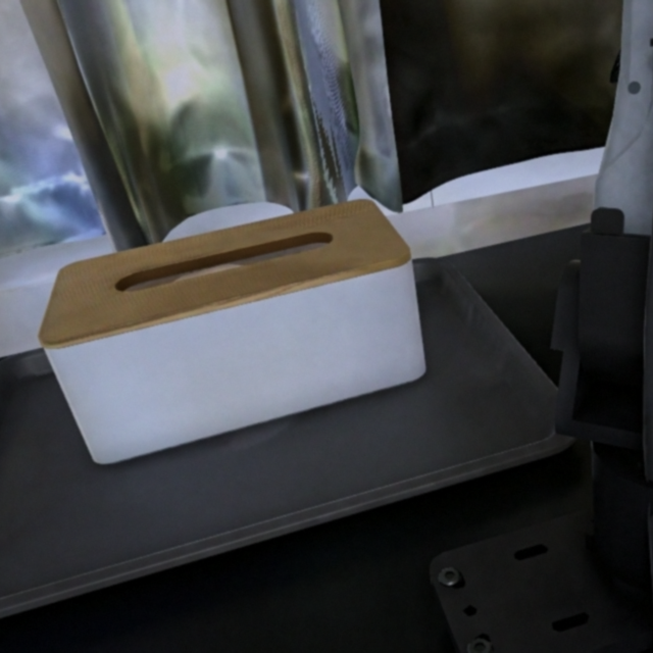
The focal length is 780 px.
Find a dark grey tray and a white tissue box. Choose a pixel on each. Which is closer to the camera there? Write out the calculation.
Dark grey tray: at (22, 435), depth ≈ 52.6 cm
White tissue box: at (168, 368), depth ≈ 46.2 cm
Depths: 46.2 < 52.6
Closer to the camera: white tissue box
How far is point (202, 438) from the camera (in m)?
0.491
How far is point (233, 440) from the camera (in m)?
0.489
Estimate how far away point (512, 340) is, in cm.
51.6
